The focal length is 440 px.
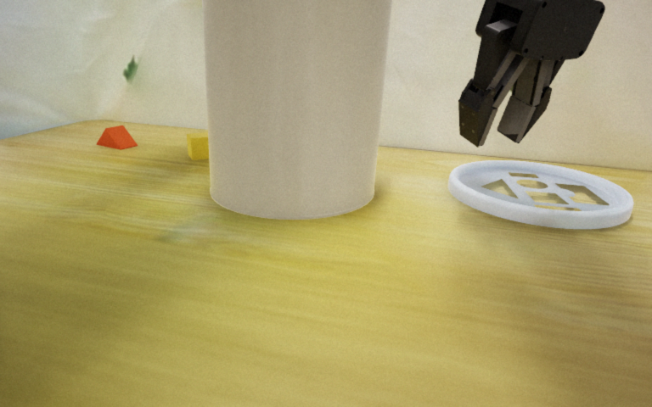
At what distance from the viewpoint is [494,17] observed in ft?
1.194

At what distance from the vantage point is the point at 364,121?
16.68 inches

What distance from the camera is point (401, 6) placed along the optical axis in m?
0.643

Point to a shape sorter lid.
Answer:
(594, 218)

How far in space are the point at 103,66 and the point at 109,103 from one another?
0.229 ft

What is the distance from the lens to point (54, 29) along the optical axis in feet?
2.406

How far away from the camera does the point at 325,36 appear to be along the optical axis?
0.370 meters

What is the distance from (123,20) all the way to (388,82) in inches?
18.43

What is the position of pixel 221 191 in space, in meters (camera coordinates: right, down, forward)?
(-0.106, -0.012, 0.448)

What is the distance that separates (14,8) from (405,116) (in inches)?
24.46

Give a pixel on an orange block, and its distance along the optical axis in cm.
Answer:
[114, 141], 64.7 cm

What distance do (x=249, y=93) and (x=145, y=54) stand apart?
0.475 m

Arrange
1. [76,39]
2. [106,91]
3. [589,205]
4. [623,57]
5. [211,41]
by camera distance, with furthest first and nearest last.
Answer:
[106,91] → [76,39] → [623,57] → [589,205] → [211,41]

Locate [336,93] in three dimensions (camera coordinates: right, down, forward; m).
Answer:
(0.009, -0.098, 0.392)

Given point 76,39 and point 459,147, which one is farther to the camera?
point 76,39

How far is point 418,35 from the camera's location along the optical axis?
0.655 m

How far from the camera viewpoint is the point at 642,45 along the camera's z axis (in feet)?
1.925

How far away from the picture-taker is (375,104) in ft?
1.421
